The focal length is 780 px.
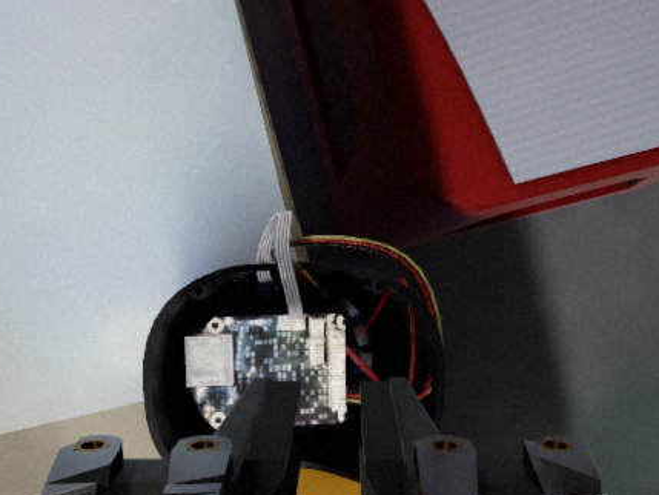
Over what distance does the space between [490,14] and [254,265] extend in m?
0.356

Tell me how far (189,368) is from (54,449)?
0.261 ft

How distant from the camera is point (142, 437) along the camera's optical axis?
0.921ft

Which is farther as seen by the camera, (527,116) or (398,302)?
(527,116)

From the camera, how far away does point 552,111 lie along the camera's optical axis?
533 millimetres

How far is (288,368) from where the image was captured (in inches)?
9.54

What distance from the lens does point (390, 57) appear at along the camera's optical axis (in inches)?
21.15

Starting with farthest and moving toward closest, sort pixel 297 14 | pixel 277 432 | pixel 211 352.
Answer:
1. pixel 297 14
2. pixel 211 352
3. pixel 277 432

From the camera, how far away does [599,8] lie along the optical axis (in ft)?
1.721

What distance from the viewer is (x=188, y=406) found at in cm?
25.7

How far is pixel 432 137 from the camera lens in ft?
1.784

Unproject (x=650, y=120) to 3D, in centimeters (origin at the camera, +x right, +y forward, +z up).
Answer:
(22.0, 53.2, 8.7)

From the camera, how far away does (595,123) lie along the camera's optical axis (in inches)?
21.00

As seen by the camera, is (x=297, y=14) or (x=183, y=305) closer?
(x=183, y=305)

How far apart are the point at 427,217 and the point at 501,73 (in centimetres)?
13.3

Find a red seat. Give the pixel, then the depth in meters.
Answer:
(412, 182), 0.556 meters

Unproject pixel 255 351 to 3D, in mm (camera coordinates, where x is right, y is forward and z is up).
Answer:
(-23, 242, -32)

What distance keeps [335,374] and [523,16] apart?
1.210 ft
